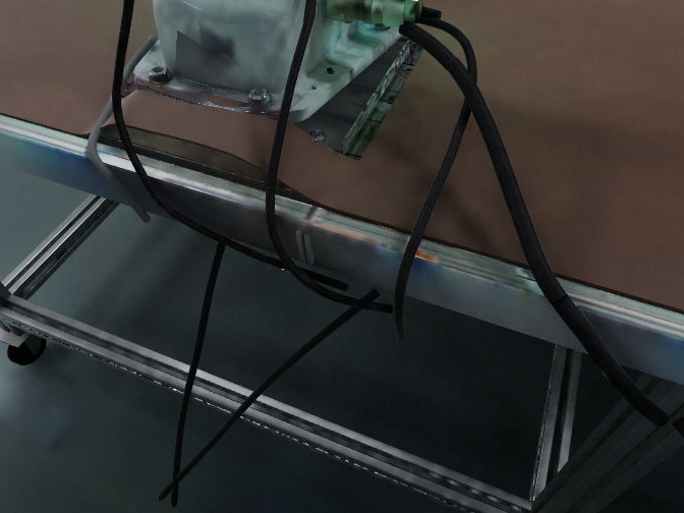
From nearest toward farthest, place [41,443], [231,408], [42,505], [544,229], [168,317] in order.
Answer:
[544,229] < [231,408] < [42,505] < [41,443] < [168,317]

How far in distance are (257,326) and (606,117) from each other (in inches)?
35.14

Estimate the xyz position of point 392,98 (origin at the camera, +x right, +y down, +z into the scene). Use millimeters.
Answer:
(39, -121, 390)

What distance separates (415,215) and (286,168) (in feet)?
0.282

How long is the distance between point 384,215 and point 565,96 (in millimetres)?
183

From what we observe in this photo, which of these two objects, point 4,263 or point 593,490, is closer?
point 593,490

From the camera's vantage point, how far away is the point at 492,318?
31.0cm

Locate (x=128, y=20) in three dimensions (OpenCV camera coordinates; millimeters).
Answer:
(-115, -128, 285)

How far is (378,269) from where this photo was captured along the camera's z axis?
320 millimetres

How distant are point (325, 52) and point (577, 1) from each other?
271mm

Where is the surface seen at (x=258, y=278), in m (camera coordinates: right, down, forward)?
(-0.187, 0.047, 1.213)

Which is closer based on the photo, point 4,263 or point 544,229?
point 544,229

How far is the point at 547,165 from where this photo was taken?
33.5 centimetres

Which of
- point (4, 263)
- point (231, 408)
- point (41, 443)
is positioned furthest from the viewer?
point (4, 263)

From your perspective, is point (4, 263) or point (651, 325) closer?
point (651, 325)

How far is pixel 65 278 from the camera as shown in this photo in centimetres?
124.1

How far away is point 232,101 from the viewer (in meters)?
0.347

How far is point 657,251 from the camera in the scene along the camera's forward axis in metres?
0.288

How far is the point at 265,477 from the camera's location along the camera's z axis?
95.3 cm

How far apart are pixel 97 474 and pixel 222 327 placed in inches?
13.05

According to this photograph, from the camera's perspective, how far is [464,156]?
1.127ft

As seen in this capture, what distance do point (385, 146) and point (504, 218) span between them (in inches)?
3.81

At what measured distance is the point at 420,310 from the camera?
113.7 centimetres
